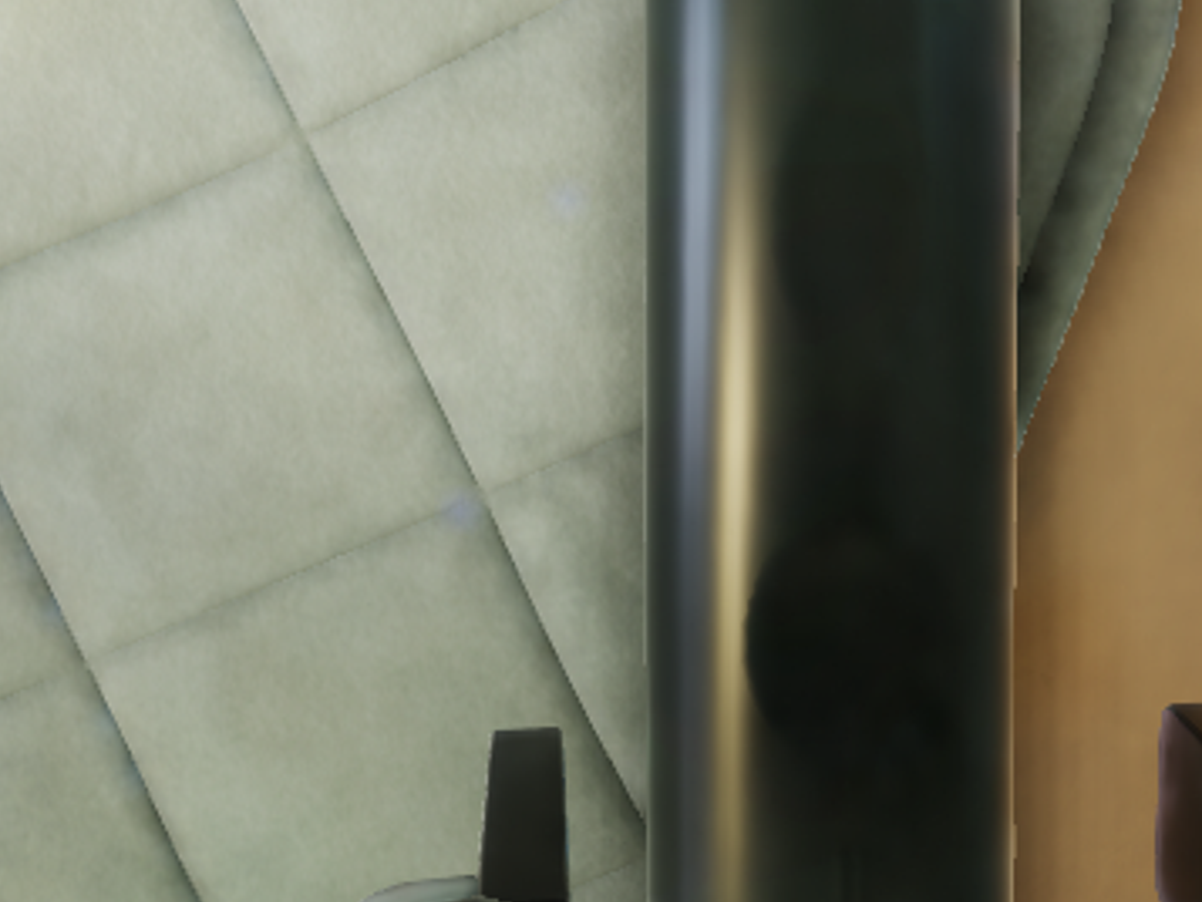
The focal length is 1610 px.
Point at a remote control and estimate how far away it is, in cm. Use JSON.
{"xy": [772, 876], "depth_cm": 18.1}
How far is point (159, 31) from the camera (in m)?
0.198
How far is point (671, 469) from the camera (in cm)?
18.5
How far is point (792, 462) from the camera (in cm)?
17.6
